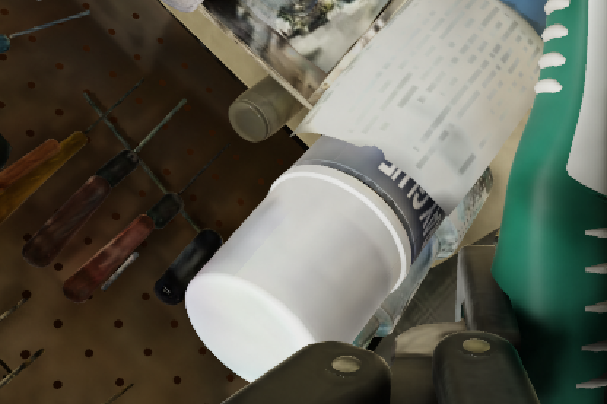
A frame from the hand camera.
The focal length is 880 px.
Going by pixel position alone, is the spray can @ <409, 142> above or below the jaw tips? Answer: above
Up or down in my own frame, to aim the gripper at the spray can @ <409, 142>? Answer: down
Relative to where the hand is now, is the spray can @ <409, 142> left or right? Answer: left
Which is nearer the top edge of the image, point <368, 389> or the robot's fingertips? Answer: the robot's fingertips
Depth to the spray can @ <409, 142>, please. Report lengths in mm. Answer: 367
